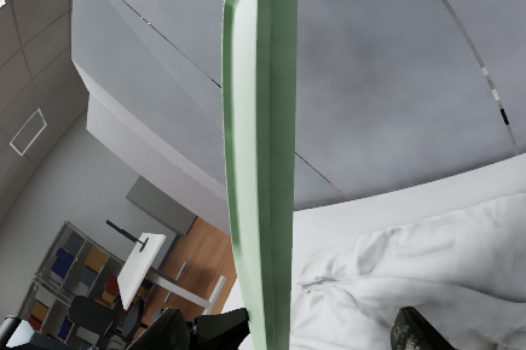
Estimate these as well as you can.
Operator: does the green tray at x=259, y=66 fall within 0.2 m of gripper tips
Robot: Yes
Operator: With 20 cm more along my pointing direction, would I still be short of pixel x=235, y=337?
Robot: No
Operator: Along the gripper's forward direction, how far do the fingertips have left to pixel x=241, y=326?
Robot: 13.1 cm
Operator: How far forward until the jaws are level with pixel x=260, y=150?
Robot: 2.4 cm
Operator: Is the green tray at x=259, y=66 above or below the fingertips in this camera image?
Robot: Above
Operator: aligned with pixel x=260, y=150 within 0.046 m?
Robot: No
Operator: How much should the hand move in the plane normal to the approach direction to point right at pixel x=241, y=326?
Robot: 5.8 cm left; 18.9 cm down
